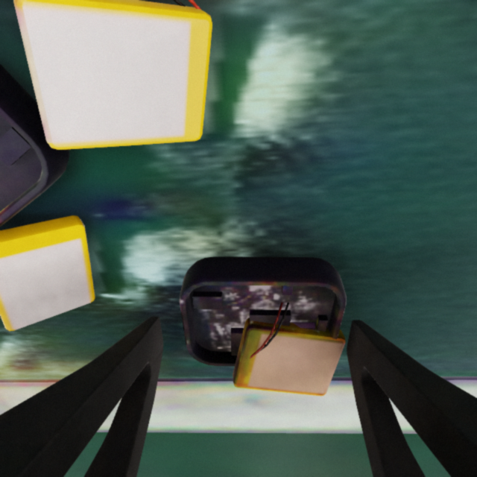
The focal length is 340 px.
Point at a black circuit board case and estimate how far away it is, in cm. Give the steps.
Location: (270, 304)
Opposite edges: (182, 324), (339, 327)
Size in the image = √((339 - 182)² + (327 - 324)²) = 157 px
Physical size ≈ 5.0 cm
Distance = focal length × physical size / size in the image = 340 × 5.0 / 157 = 10.8 cm
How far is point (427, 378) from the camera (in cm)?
7.4
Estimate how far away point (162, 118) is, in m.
0.074
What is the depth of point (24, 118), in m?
0.074
